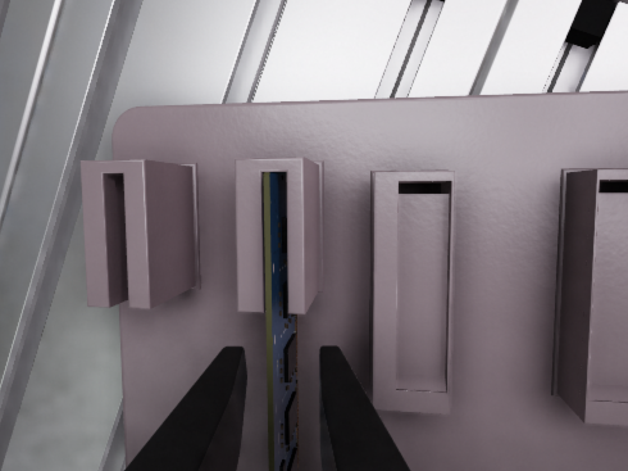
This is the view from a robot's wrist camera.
What depth does the camera see pixel 141,152 at? (in cm) Roughly is fine. Format: JSON
Answer:
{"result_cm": 12}
What depth does the camera see pixel 595,176 at? (in cm) Roughly is fine. Format: JSON
Answer:
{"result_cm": 9}
What depth does the camera see pixel 326,259 at? (in cm) Roughly is fine. Format: JSON
Answer:
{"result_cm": 12}
